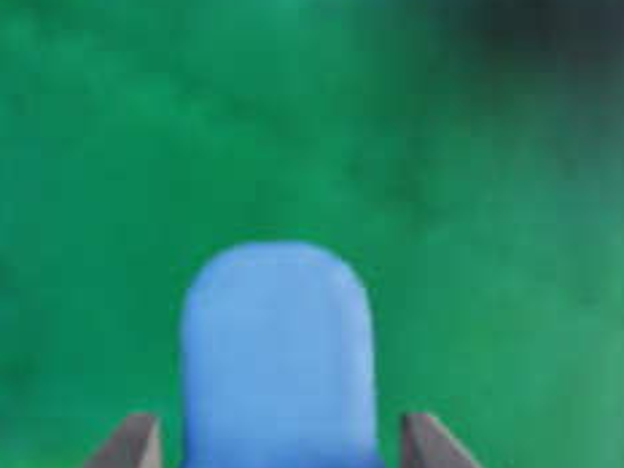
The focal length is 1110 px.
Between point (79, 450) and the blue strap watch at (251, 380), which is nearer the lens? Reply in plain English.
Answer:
The blue strap watch at (251, 380) is the nearer one.
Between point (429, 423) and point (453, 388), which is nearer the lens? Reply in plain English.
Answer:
Point (429, 423) is the nearer one.
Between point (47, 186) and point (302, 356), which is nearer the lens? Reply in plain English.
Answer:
Point (302, 356) is the nearer one.
